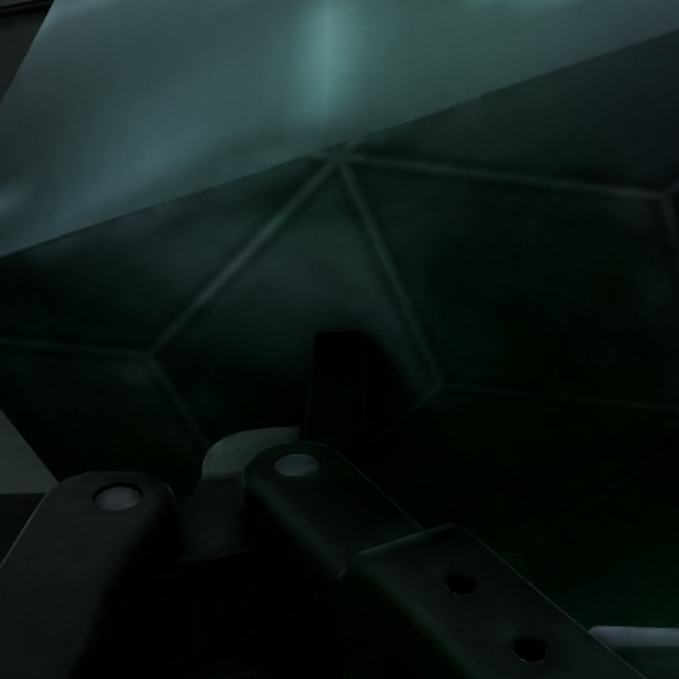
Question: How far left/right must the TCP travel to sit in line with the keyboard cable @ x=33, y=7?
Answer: left 106 mm

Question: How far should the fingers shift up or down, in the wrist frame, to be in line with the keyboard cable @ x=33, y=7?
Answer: up 43 mm

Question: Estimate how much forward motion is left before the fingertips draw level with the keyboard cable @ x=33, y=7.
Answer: 91 mm

